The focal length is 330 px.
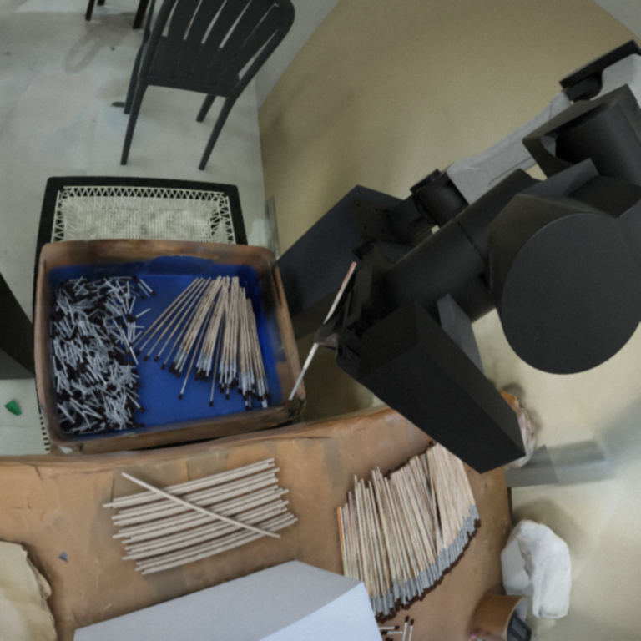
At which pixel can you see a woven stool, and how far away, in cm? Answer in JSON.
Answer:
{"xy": [136, 189], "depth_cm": 56.6}

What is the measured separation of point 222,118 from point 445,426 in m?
1.284

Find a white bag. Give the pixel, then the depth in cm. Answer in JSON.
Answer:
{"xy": [528, 566], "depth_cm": 34.7}

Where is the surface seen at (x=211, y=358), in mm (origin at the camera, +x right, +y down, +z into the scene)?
(-182, 63, 525)

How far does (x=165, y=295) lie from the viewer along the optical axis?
526 mm

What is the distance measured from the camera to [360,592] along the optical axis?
0.178m

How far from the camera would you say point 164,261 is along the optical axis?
50.6 centimetres

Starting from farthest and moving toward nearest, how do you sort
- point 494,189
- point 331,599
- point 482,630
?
1. point 482,630
2. point 331,599
3. point 494,189

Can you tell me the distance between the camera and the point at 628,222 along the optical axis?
6.4cm

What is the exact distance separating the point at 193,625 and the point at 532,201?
31.3 cm

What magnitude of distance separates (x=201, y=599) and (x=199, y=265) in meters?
0.502

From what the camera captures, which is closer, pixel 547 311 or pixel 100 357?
pixel 547 311

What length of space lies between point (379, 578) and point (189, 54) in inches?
49.62

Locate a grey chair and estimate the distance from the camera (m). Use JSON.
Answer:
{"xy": [167, 53], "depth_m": 0.676}

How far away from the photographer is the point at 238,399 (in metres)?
0.545

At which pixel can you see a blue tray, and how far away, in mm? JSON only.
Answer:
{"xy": [255, 266], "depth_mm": 604}

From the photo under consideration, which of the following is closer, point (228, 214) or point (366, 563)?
point (366, 563)

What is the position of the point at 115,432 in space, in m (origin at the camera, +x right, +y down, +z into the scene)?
(-0.305, 0.167, 0.404)

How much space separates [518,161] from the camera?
1.030ft

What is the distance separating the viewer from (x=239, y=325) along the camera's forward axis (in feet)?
1.921

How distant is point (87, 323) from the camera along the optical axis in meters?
0.407
